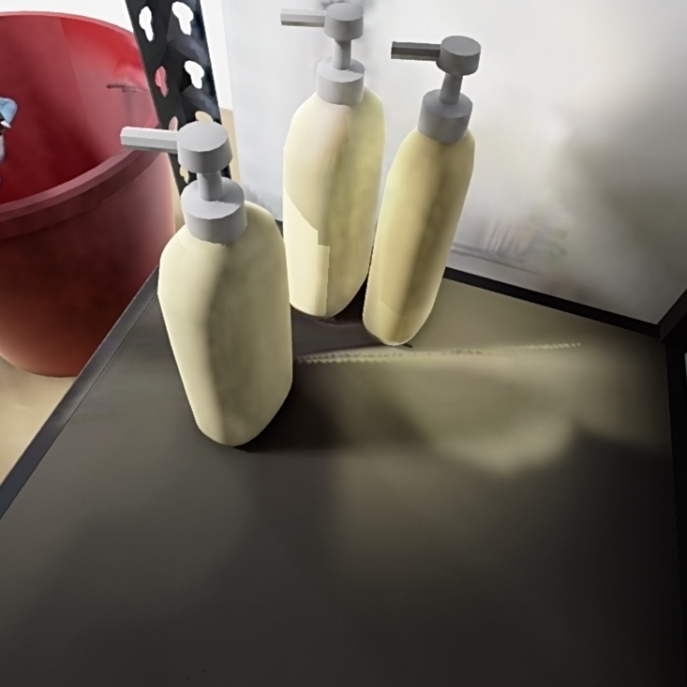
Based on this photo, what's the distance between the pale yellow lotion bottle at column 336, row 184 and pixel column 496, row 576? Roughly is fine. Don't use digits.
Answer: twenty-three centimetres
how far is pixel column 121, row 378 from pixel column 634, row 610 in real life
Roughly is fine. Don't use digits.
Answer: thirty-three centimetres
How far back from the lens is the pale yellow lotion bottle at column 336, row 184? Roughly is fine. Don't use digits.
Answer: twenty-nine centimetres
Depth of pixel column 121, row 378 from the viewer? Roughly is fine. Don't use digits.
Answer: thirty-seven centimetres
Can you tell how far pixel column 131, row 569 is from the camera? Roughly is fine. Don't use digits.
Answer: thirty-one centimetres
